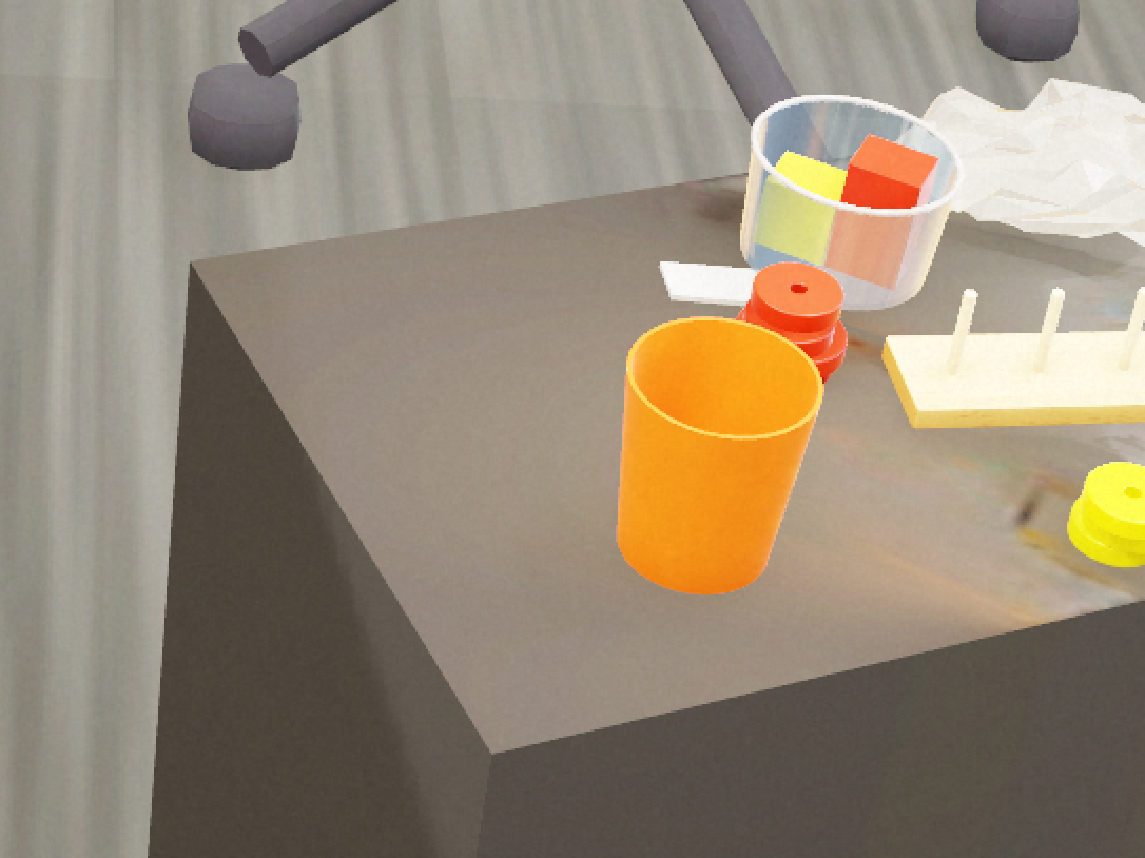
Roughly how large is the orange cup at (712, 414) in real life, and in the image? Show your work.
Physical size ≈ 10.9 cm
Endpoints: (656, 583), (743, 322)
Size in pixels = √((743 − 656)² + (583 − 322)²) = 275 px
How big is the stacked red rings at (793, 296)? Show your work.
Physical size ≈ 3.8 cm
Endpoints: (753, 288), (840, 306)
Size in pixels = √((840 − 753)² + (306 − 288)²) = 89 px
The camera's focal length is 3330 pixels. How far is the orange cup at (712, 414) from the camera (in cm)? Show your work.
Depth = focal length × physical size ÷ size in pixels = 3330 × 10.9 ÷ 275 = 132.0 cm
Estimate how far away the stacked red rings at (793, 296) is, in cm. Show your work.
Depth = focal length × physical size ÷ size in pixels = 3330 × 3.8 ÷ 89 = 142.2 cm
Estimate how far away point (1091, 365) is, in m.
1.459
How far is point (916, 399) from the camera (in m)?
1.421
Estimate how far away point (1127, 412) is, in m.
1.443
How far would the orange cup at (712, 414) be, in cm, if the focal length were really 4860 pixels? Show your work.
Depth = focal length × physical size ÷ size in pixels = 4860 × 10.9 ÷ 275 = 192.6 cm
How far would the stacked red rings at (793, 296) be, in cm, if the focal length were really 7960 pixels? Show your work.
Depth = focal length × physical size ÷ size in pixels = 7960 × 3.8 ÷ 89 = 339.9 cm
